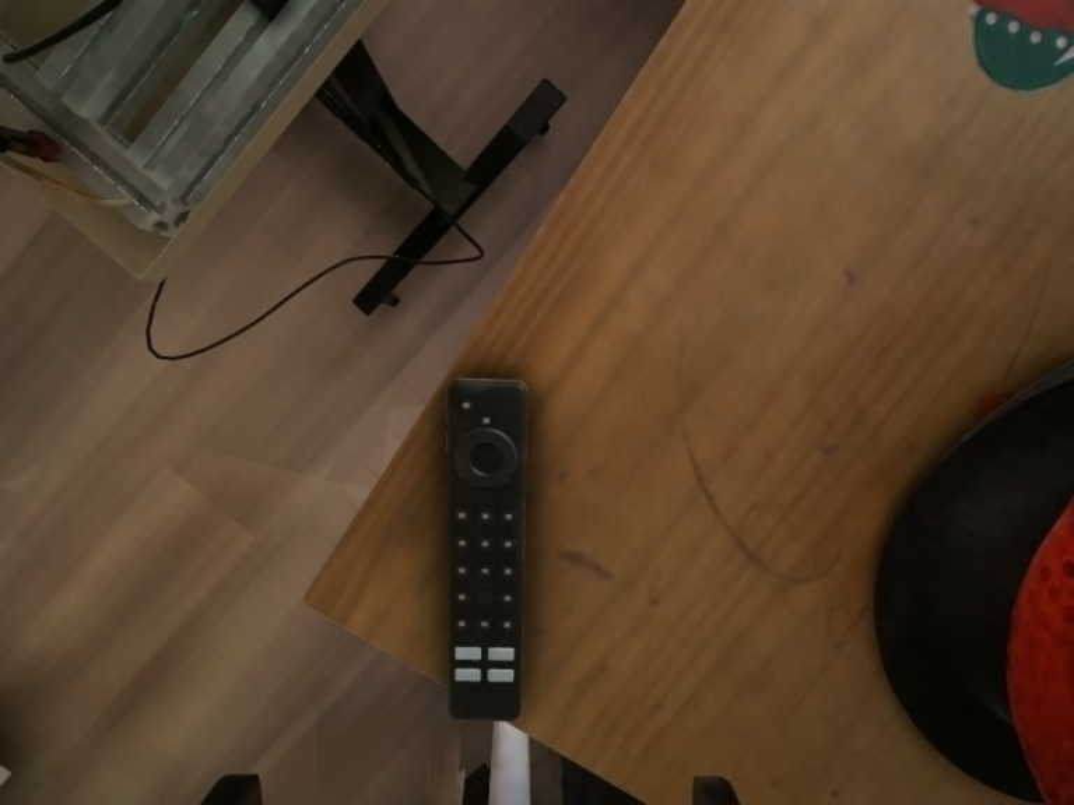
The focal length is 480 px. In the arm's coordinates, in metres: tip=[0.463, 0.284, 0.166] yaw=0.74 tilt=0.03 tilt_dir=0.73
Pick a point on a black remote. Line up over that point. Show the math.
Black remote: pixel (481, 530)
Going straight down, the gripper lands at: (503, 569)
Error right in the image ≈ -0.009 m
Error up in the image ≈ 0.016 m
Image right, in the arm's axes = (cos(yaw), sin(yaw)) = (cos(0.74), sin(0.74)) = (0.738, 0.674)
Image up, in the arm's axes = (-sin(yaw), cos(yaw)) = (-0.674, 0.738)
Move = error right · image right + error up · image up = -0.009 · (0.738, 0.674) + 0.016 · (-0.674, 0.738) = (-0.017, 0.006) m
Target = tip + move = (0.463, 0.284) + (-0.017, 0.006) = (0.446, 0.290) m
Distance to move = √((-0.017)² + 0.006²) = 0.018 m
Lined up already (within 0.02 m)? 0.018 < 0.02, so yes
